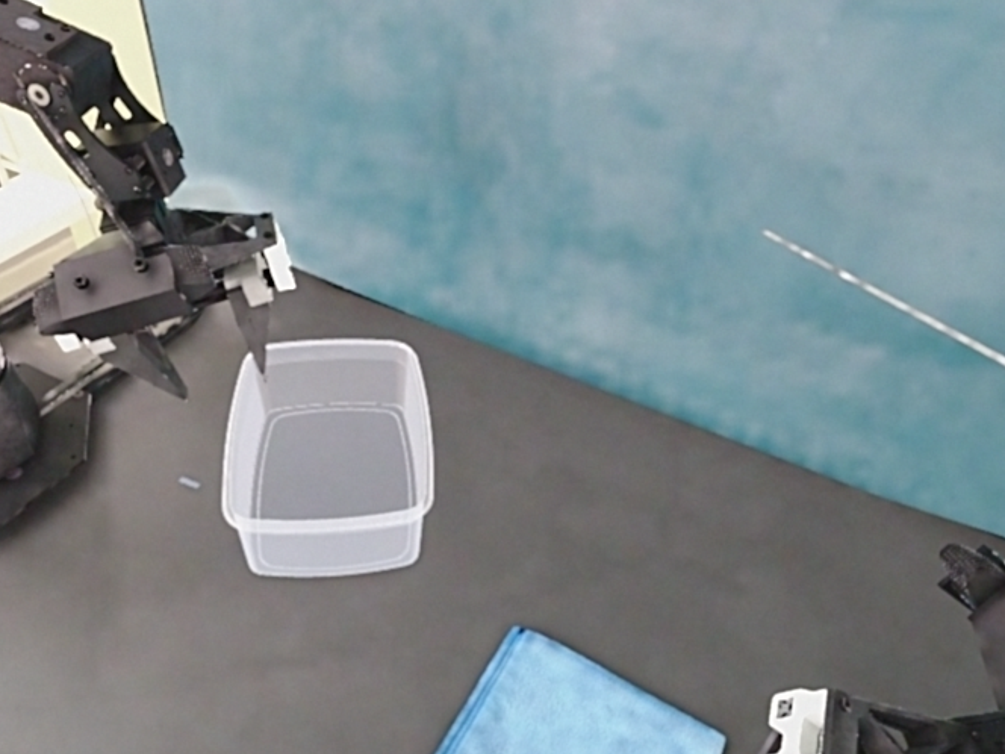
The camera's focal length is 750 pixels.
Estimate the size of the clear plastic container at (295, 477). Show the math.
Actual size ≈ 15.5 cm
Edges: (225, 458), (432, 458)
Size in the image = 432 - 225 = 207 px
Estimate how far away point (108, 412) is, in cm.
69.3
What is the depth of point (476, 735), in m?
0.49
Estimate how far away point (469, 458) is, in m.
0.68
